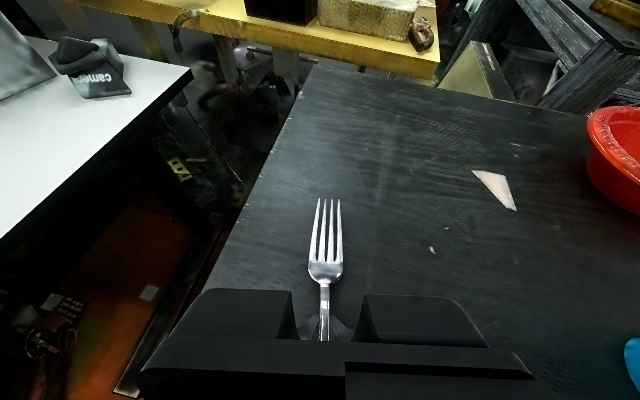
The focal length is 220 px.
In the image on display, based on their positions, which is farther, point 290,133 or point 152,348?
point 152,348

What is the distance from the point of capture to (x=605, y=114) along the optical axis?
0.25 metres

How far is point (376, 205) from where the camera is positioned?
219 mm

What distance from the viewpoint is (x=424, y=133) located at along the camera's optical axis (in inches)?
11.32

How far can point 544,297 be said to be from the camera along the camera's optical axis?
0.594 ft

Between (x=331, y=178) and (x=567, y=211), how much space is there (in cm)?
25.6

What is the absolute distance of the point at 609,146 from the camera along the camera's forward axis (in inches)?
8.65

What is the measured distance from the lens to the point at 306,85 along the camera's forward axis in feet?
1.08

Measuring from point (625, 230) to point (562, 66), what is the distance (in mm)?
346

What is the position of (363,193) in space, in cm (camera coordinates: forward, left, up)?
(22.6, -4.5, 0.7)

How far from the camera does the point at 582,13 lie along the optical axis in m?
0.38

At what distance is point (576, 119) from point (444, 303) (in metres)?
0.49

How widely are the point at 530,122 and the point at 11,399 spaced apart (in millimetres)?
1253

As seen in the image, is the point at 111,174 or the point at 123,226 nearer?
the point at 123,226

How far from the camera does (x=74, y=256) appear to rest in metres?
0.88

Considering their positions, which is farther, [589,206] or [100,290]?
[100,290]

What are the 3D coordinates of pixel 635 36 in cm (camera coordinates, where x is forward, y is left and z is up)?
(33.2, -48.2, 25.0)
